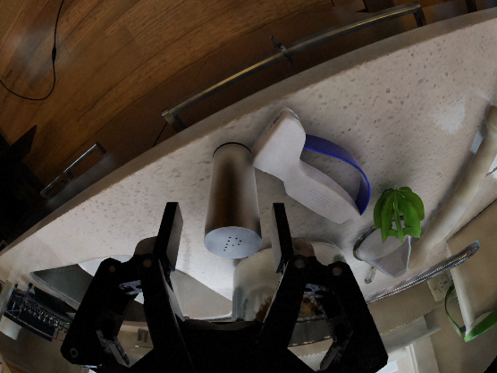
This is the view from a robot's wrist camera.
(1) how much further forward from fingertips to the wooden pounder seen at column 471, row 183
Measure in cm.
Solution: The wooden pounder seen at column 471, row 183: 2.1 cm.
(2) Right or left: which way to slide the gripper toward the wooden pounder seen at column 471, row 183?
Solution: Right, as far as I can tell.
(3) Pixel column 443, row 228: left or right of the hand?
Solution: right
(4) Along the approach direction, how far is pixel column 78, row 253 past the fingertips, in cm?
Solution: 4.8 cm more.
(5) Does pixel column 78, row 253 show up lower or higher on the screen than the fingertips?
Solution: Pixel column 78, row 253 is lower in the shot.
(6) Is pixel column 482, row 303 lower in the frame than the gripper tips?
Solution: Yes.
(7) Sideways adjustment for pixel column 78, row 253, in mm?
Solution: Roughly 257 mm left.
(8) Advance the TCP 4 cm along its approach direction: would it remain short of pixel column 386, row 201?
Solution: no
